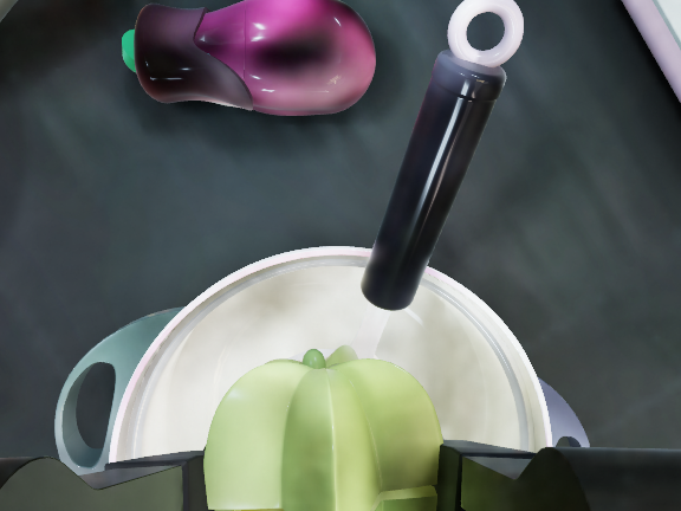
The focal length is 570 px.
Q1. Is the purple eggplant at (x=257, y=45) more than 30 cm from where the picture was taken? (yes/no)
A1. No

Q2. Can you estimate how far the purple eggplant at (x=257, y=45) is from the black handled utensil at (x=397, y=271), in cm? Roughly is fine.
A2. 8

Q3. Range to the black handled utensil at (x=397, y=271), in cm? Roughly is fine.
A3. 13

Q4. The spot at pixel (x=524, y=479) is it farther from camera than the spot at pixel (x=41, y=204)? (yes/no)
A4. No

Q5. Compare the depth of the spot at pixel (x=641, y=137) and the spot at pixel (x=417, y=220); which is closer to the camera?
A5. spot at pixel (x=417, y=220)

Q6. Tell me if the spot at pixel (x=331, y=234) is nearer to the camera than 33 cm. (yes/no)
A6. Yes

